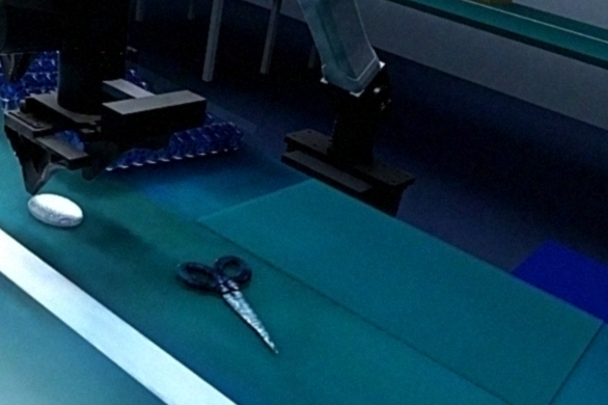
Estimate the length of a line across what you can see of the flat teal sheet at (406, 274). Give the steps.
Real span ≈ 39.3 cm
Edge pixels: (267, 194), (571, 370)
Apparent span = sqrt((571 - 267)^2 + (370 - 194)^2) = 351 px
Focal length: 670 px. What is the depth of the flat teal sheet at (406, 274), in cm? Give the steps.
Distance = focal length * real span / apparent span = 670 * 39.3 / 351 = 75.0 cm
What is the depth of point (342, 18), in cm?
79.5
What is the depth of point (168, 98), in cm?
56.0
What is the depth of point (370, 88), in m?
0.894
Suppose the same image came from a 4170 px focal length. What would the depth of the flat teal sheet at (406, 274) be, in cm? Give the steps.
Distance = focal length * real span / apparent span = 4170 * 39.3 / 351 = 466.9 cm
